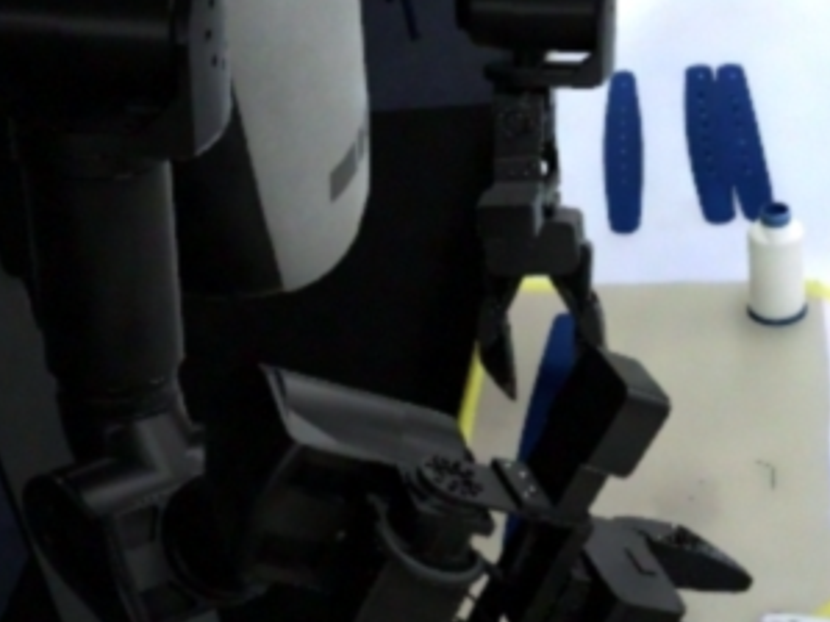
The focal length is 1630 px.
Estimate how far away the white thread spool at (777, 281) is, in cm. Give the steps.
Real span ≈ 11.6 cm
Endpoints: (777, 203), (777, 324)
Span in pixels = 324 - 203 = 121 px
Distance from the camera = focal length · real span / span in pixels = 1630 · 11.6 / 121 = 156.3 cm
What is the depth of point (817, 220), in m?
1.714
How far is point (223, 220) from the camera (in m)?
1.102
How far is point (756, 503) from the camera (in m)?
1.356
